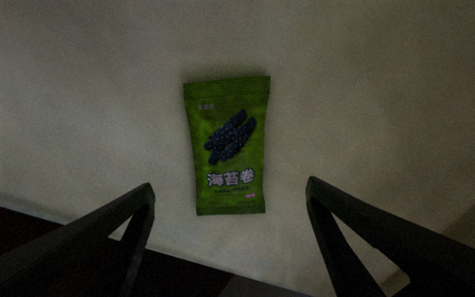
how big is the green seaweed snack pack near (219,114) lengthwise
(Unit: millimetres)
147
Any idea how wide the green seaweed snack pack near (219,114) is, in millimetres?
70
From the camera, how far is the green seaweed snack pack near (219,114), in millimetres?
139
